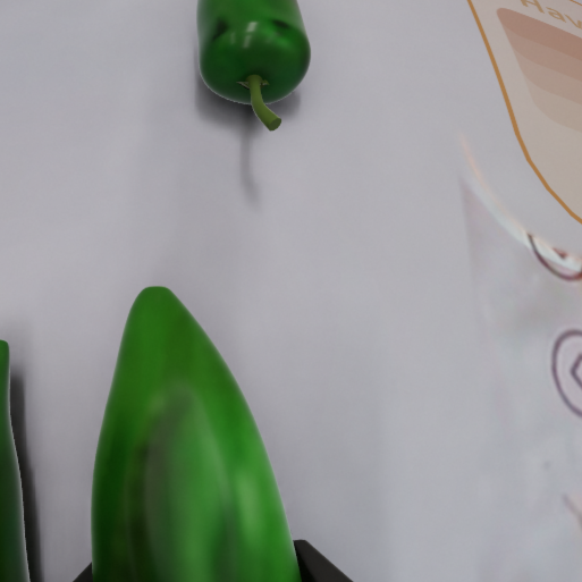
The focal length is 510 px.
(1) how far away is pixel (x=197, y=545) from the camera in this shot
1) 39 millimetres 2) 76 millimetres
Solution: 2)
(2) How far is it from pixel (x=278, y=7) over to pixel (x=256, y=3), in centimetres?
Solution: 0.9 centimetres.
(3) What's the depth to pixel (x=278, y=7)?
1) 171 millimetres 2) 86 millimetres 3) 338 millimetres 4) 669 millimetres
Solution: 1)
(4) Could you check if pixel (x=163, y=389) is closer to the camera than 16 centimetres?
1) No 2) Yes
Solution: 2)
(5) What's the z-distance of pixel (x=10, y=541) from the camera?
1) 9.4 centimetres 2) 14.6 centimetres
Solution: 1)
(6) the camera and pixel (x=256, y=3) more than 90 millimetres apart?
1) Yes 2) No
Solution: 1)
